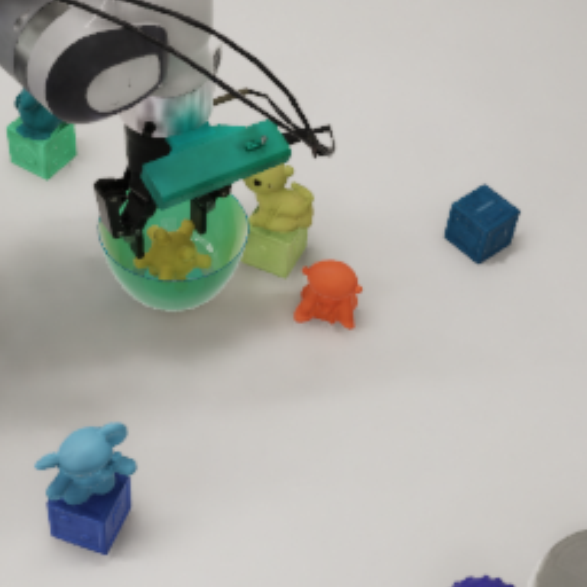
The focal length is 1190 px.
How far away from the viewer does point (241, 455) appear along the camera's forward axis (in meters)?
1.112

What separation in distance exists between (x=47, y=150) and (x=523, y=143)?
0.568 meters

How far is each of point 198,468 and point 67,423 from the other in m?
0.133

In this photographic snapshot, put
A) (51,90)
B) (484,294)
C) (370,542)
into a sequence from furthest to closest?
(484,294), (370,542), (51,90)

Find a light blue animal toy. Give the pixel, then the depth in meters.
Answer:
(99, 466), 0.951 meters

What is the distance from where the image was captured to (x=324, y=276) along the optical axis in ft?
3.840

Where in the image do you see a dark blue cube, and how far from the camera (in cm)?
[489,223], 126.7 cm

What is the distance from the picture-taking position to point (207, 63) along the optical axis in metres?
1.025

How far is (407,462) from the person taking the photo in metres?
1.121

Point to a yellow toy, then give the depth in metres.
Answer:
(294, 212), 1.217 metres

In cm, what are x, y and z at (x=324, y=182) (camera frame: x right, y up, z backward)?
(3.6, 12.8, -136.7)

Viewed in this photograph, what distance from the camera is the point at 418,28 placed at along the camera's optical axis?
158.1cm

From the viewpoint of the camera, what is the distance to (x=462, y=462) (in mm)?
1125

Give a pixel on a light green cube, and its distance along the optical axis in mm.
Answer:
(271, 246), 1237 mm

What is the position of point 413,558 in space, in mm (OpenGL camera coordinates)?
(106, -233, -1054)

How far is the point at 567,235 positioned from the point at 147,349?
495mm

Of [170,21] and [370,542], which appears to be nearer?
[170,21]

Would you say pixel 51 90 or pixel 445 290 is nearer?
pixel 51 90

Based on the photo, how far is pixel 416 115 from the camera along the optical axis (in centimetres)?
145.9

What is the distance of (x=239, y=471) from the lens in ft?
3.609

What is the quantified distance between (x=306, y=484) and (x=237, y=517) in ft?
0.236
